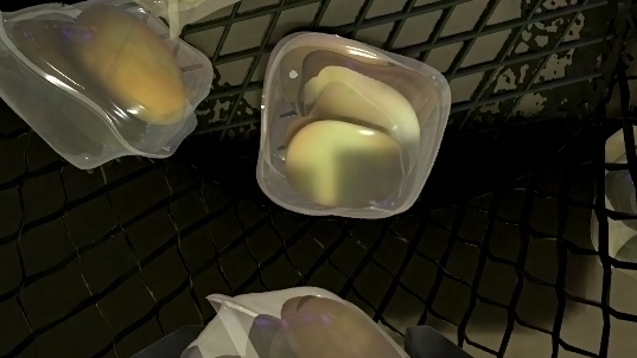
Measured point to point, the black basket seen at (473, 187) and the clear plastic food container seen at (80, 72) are 10 cm apart.
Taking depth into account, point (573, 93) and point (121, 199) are 12 cm apart.
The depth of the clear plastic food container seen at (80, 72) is 13 cm.
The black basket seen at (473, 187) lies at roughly 18 cm from the camera.
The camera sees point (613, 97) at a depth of 17 cm.
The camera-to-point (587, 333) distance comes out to 21 cm.
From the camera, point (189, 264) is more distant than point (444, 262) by 3 cm.
